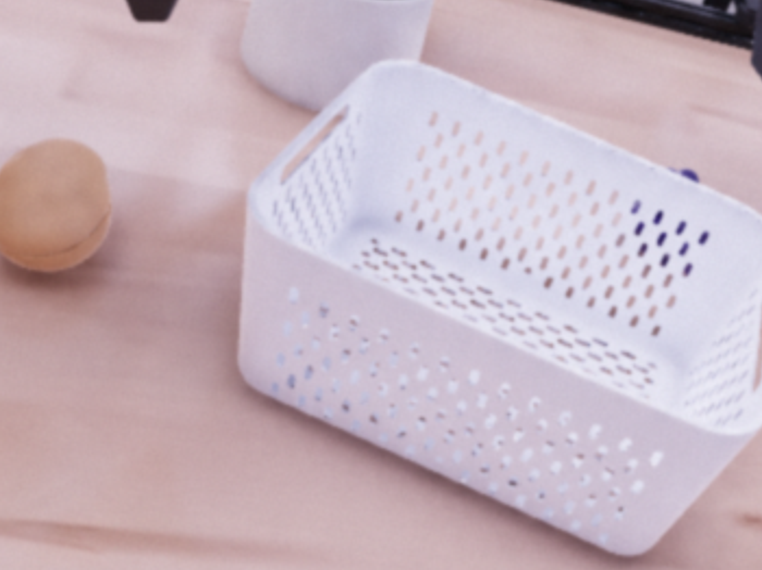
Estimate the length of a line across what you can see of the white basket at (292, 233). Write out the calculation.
True size ≈ 15.9 cm
Opposite edges: (433, 469), (586, 133)
Size in pixels = √((586 - 433)² + (469 - 133)²) = 369 px
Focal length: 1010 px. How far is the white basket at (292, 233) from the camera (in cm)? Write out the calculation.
Distance from the camera = focal length × true size / size in pixels = 1010 × 15.9 / 369 = 43.5 cm
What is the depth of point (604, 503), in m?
0.359
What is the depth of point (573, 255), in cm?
47.2
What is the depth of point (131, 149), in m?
0.477
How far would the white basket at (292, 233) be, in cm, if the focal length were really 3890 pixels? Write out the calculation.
Distance from the camera = focal length × true size / size in pixels = 3890 × 15.9 / 369 = 167.6 cm
